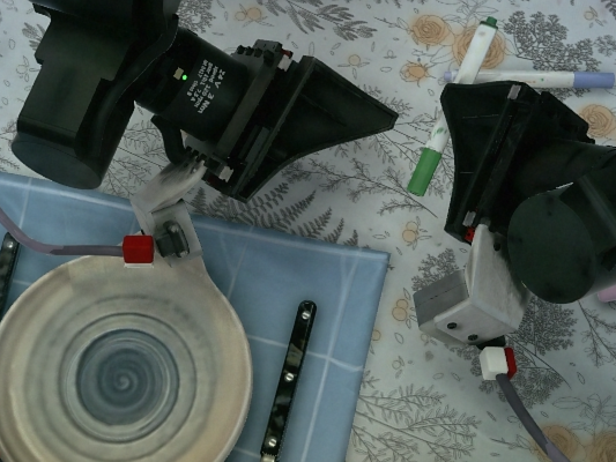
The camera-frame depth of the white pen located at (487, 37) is 791 mm.
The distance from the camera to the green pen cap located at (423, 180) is 784 mm.
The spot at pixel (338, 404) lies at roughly 845 mm from the camera.
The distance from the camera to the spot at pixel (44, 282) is 853 mm.
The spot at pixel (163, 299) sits 862 mm from the camera.
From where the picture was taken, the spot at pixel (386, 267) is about 877 mm away.
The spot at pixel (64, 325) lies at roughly 859 mm from the camera.
